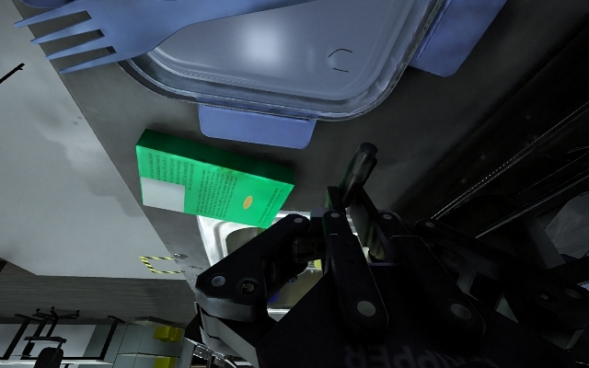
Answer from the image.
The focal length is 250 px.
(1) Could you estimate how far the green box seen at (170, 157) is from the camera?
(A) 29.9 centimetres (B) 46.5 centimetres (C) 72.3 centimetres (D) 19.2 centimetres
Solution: D
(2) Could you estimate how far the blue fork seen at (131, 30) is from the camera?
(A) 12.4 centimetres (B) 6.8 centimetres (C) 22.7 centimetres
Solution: A
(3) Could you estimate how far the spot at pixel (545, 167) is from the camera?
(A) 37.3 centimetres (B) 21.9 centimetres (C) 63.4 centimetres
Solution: B
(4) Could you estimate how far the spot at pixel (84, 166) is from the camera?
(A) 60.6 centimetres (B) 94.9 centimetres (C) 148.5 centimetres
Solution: C
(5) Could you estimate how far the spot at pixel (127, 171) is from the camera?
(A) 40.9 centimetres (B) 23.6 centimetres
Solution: B
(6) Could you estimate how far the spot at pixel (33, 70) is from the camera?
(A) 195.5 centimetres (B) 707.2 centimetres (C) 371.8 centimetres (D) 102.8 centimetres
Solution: D
